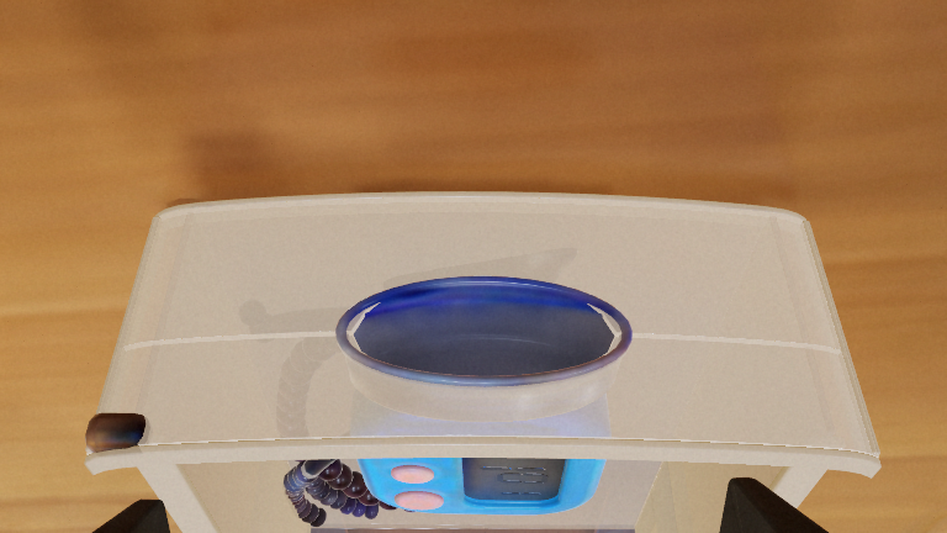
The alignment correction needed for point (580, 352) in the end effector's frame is 2.4 centimeters to the right and 1.1 centimeters down.
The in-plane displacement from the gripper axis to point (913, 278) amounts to 10.5 centimeters to the right and 1.6 centimeters down.
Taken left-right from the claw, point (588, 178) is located 2.7 centimeters to the right.
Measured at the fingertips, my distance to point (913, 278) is 14.1 centimeters.
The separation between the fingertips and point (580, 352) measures 6.2 centimeters.
